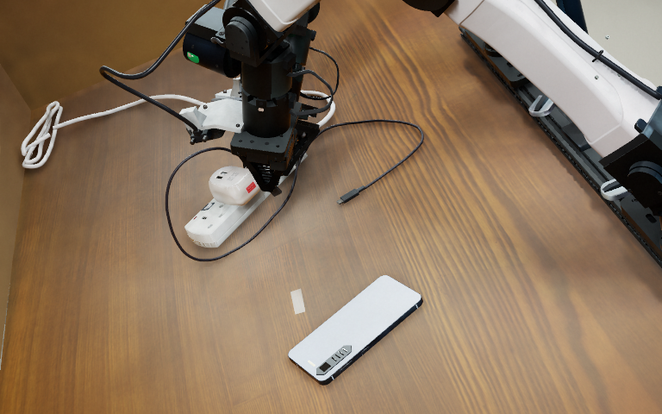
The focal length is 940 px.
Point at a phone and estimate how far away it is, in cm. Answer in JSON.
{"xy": [344, 330], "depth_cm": 100.6}
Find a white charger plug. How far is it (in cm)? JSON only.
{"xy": [241, 184], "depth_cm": 122.0}
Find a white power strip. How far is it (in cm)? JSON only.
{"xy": [231, 216], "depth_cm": 123.1}
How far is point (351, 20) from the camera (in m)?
1.634
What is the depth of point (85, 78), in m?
1.800
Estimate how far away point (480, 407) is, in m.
0.871
